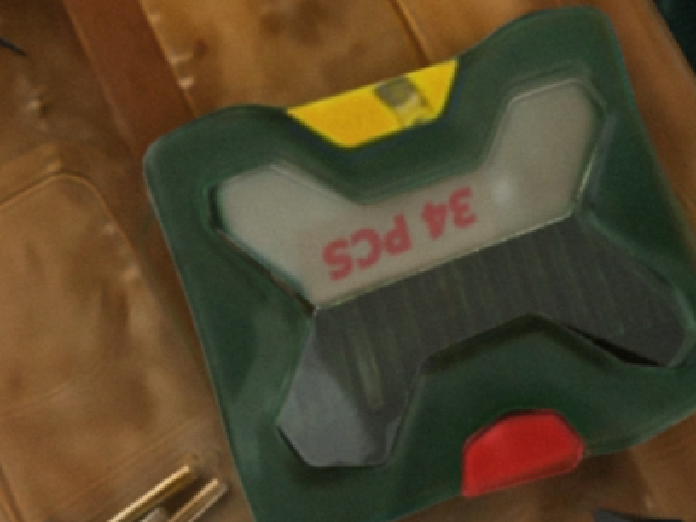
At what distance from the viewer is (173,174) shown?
284mm

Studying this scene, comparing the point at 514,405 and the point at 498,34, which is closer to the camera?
the point at 514,405

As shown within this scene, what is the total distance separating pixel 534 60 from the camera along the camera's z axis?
0.288 metres

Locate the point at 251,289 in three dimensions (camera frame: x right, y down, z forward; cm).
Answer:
(-3.1, 0.9, 27.6)

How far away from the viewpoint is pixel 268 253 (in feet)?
0.927

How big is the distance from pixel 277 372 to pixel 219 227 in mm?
53

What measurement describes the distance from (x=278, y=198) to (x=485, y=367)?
0.296ft

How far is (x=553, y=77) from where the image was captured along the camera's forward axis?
28.9 cm

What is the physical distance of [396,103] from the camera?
0.940 feet

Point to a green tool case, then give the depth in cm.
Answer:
(357, 386), 27.4 cm

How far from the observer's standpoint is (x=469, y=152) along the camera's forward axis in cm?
28.4

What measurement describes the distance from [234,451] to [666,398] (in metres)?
0.141

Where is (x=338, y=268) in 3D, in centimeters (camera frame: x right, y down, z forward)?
(-0.3, 0.2, 28.2)

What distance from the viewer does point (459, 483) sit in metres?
0.264

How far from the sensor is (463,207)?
0.936ft

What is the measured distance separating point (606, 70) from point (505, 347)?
105 millimetres
